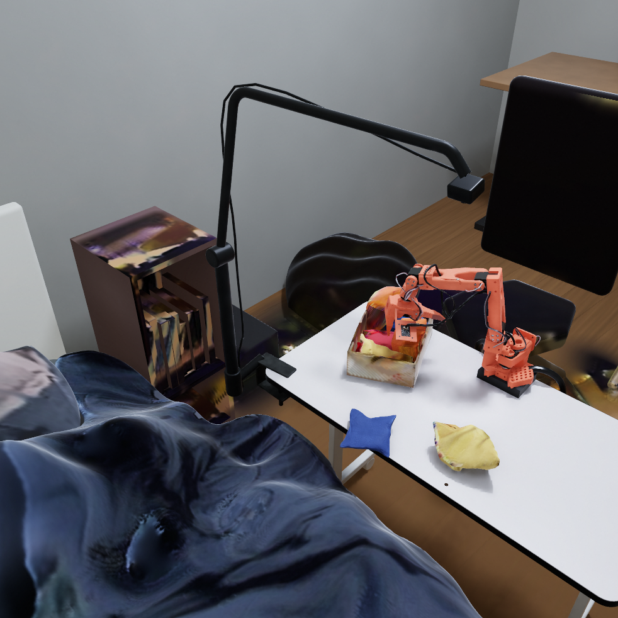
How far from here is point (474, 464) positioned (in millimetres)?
1098

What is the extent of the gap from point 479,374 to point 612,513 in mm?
382

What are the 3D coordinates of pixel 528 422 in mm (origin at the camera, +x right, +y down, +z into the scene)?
(443, 230, 1237)

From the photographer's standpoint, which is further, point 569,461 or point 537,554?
point 569,461

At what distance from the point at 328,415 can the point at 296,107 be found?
608 millimetres

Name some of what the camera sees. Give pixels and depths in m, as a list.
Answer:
- open box (408, 371): 1.296 m
- yellow bag (457, 456): 1.115 m
- blue bag (377, 429): 1.187 m

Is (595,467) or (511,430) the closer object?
(595,467)

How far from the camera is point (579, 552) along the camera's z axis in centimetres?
99.9

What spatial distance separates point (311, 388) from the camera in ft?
4.33

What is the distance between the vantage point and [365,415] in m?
1.25

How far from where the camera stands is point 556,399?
1.29 metres

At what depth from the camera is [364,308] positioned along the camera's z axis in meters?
1.56

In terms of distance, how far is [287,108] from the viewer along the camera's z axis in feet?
3.28

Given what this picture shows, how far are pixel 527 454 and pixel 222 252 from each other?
699 millimetres

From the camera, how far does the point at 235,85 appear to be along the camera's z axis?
1070 millimetres

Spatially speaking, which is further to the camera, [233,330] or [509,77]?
[509,77]

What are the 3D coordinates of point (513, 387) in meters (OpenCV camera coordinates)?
(0.431, 0.166, 1.289)

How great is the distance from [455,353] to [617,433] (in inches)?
14.45
